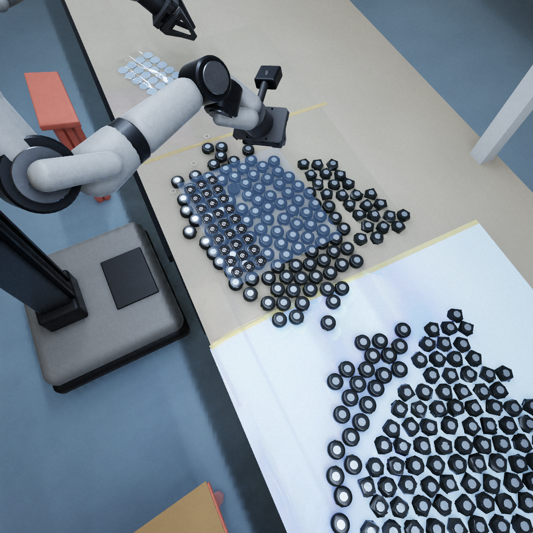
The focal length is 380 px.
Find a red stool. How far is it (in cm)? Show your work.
Location: (49, 116)
Edge pixels: (36, 117), (70, 102)
Apparent span = √((70 - 36)² + (117 - 102)²) = 37 px
Actual span ≈ 12.7 cm
Distance from the camera = focal length · actual span / apparent span = 380 · 12.7 / 37 = 130.4 cm
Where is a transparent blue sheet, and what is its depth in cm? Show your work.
Location: (285, 229)
Edge pixels: (205, 236), (306, 186)
Apparent span = √((306 - 205)² + (236 - 186)²) = 113 px
Actual span ≈ 25.7 cm
Distance from the camera = focal length · actual span / apparent span = 380 · 25.7 / 113 = 86.4 cm
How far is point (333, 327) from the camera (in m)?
0.73
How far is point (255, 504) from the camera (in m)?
1.24
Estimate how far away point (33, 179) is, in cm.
41.4
